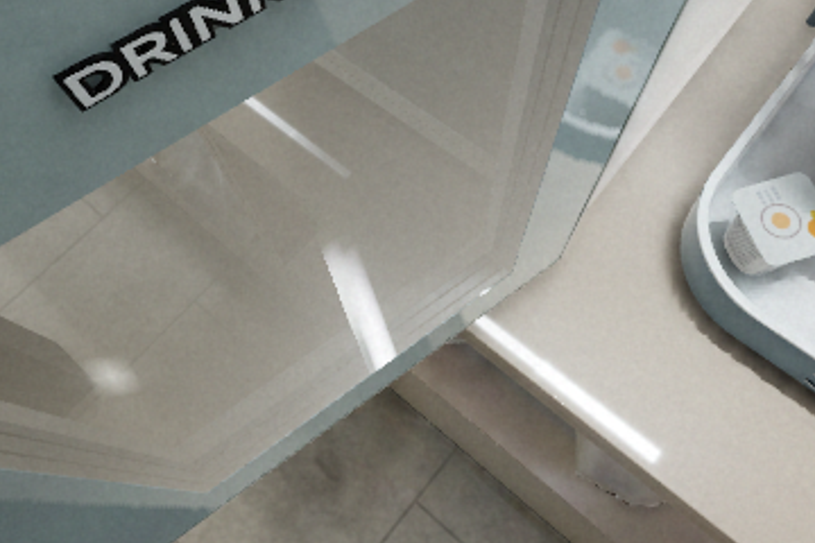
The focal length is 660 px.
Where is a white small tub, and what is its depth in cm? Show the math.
Location: (770, 216)
Edges: (763, 181), (791, 262)
Span in the image = √((791 − 763)² + (262 − 181)²) = 86 px
Real span ≈ 6.5 cm
Distance from the camera = focal length × real span / span in the image = 660 × 6.5 / 86 = 49.9 cm
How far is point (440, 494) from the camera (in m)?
1.311
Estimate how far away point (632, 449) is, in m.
0.495
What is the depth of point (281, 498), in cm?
131.9
